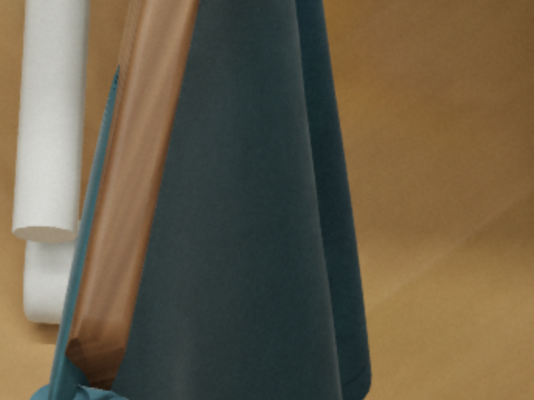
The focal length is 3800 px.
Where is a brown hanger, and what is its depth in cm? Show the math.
Position in the image: (131, 137)
Edge pixels: (104, 161), (162, 173)
Apparent span = √((162 − 104)² + (173 − 161)²) = 59 px
Actual span ≈ 1.3 cm
Depth = focal length × actual span / apparent span = 3800 × 1.3 / 59 = 83.7 cm
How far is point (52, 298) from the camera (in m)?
1.990
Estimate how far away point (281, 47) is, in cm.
95.7
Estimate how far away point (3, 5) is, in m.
2.151
